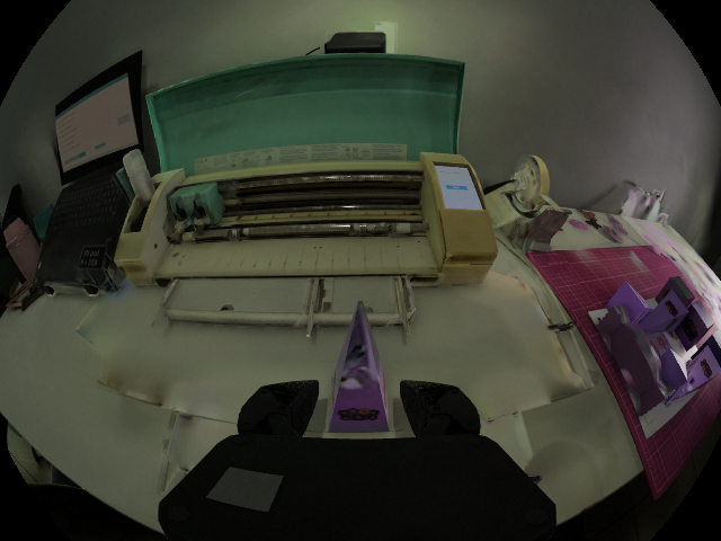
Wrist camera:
the surface at (86, 168) camera depth ... 37 cm.
the paper pyramid at (349, 399) camera depth ... 19 cm.
the cream cutting machine at (295, 192) camera depth ... 42 cm.
the clear tape dispenser at (540, 231) camera depth ... 39 cm.
the surface at (272, 325) camera depth ... 31 cm.
the surface at (175, 266) camera depth ... 35 cm.
